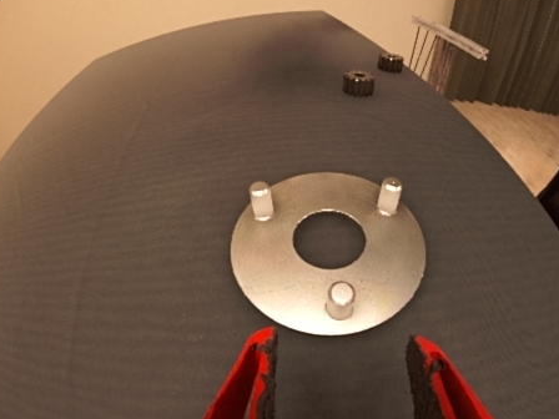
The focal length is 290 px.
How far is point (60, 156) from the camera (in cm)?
28.6
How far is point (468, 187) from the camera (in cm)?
24.4
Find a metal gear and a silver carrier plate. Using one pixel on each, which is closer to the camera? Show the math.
Metal gear: pixel (362, 80), depth ≈ 31.5 cm
Silver carrier plate: pixel (378, 222), depth ≈ 20.5 cm
Depths: 20.5 < 31.5
Answer: silver carrier plate
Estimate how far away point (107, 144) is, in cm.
28.9
